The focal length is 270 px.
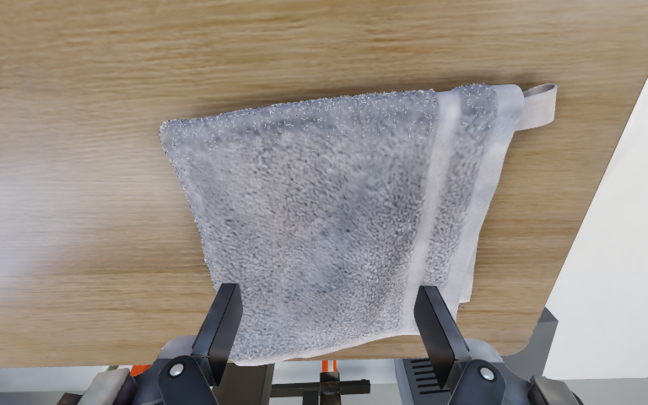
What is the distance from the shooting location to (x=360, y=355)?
0.795 feet

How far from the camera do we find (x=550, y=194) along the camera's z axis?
0.17 meters

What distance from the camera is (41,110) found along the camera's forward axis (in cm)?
14.8

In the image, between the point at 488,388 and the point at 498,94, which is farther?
the point at 498,94

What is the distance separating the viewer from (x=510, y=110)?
123 mm

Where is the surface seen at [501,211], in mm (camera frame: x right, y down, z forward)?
(116, 6, 176)

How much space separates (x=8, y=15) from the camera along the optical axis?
5.06 inches

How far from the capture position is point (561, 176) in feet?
0.54

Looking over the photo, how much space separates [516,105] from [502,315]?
176 millimetres

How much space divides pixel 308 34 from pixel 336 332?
179 millimetres

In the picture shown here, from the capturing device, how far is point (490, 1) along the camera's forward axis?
126mm

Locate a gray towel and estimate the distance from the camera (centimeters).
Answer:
[299,206], 15.1 centimeters

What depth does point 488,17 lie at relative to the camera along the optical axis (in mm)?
128

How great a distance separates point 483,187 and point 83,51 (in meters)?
0.21

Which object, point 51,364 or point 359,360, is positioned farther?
point 359,360

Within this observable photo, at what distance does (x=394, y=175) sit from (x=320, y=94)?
0.06 metres

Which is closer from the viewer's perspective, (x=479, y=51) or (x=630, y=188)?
(x=479, y=51)

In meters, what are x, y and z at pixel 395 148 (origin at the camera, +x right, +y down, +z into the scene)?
(0.034, -0.026, 0.130)
